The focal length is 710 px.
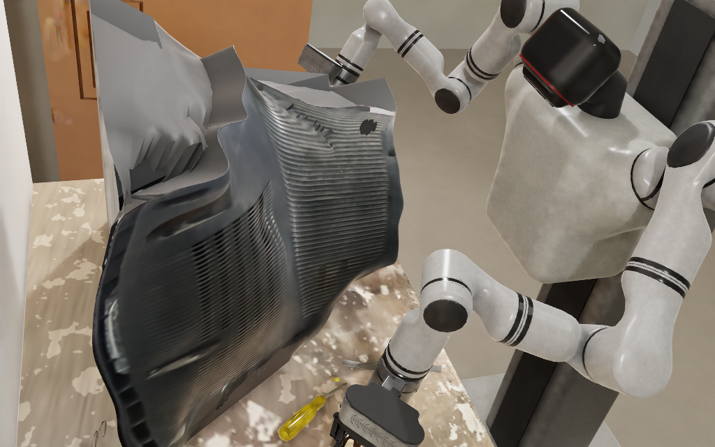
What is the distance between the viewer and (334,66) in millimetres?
1292

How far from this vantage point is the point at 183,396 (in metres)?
0.924

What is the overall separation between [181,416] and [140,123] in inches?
15.83

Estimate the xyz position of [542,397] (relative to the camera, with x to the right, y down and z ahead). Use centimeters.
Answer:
(36.6, 34.4, 140.7)

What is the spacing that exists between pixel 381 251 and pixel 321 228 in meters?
0.134

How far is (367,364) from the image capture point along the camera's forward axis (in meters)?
1.203

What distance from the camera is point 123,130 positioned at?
2.602ft

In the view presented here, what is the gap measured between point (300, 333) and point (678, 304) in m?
0.579

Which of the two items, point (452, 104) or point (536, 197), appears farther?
point (452, 104)

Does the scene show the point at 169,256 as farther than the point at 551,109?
No

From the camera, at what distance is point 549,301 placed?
1354 millimetres

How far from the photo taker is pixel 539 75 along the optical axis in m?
0.938

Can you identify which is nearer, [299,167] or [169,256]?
[169,256]

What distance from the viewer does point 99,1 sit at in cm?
107.6

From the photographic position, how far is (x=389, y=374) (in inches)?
32.79

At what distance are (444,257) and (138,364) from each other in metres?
0.383

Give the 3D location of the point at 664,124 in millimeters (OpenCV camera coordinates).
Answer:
(449, -145, 1041)
